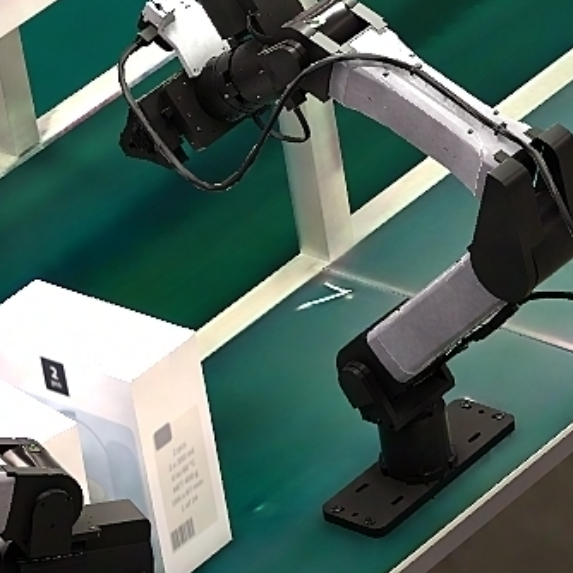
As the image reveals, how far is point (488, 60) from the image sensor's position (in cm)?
512.1

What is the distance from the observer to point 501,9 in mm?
5207

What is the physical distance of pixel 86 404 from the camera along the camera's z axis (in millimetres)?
4350

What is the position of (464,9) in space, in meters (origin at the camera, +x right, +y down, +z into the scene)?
(0.182, -0.285, 5.218)

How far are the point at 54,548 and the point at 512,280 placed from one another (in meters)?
0.50

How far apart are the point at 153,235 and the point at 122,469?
59.8 centimetres

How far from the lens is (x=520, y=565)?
219.99 inches

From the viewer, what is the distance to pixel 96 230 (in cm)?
494.8

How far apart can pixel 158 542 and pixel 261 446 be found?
0.746 feet

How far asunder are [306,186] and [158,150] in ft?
1.35

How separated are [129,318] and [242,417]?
0.27 m

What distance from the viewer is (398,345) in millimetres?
4389

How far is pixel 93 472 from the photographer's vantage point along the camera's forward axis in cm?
439.3

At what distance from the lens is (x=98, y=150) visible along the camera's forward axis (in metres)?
5.08

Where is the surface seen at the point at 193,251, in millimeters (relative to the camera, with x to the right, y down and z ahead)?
(-90, -34, 4889)

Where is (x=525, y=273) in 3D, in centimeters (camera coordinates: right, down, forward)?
(19.8, -1.1, 419.7)

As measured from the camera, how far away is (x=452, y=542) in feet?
14.56
